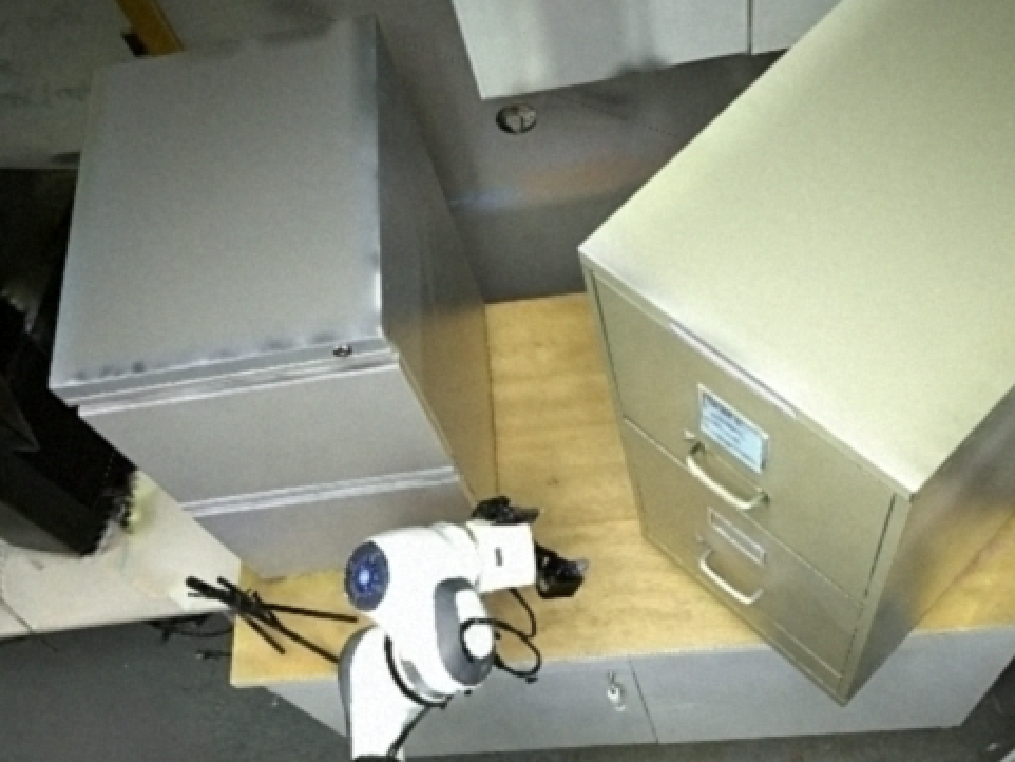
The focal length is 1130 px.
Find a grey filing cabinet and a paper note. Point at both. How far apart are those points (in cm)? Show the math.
Grey filing cabinet: pixel (241, 349), depth ≈ 120.7 cm
Paper note: pixel (741, 435), depth ≈ 109.2 cm
Offset in the image plane ≈ 51.8 cm
Depth offset = 120.7 - 109.2 = 11.5 cm
Total distance = √(offset in the image plane² + depth offset²) = √(51.8² + 11.5²) = 53.1 cm
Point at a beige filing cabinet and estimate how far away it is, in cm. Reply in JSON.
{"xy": [923, 201], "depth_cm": 102.6}
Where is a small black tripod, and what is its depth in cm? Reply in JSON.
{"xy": [247, 604], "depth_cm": 160.4}
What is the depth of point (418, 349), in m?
1.366
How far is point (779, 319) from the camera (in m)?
0.998
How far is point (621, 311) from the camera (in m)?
1.106
